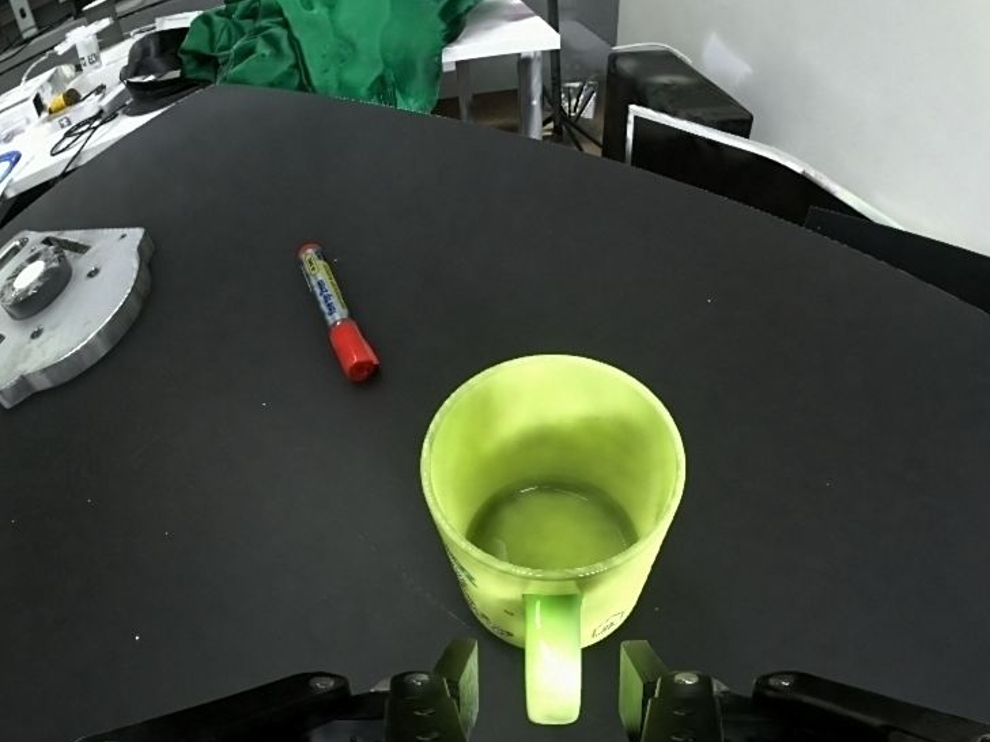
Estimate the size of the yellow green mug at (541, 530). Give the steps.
True size ≈ 8.2 cm
Edges: (421, 478), (647, 576)
Size in the image = √((647 - 421)² + (576 - 478)²) = 246 px
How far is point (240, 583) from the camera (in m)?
0.259
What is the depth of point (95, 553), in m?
0.264
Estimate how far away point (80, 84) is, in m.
0.877
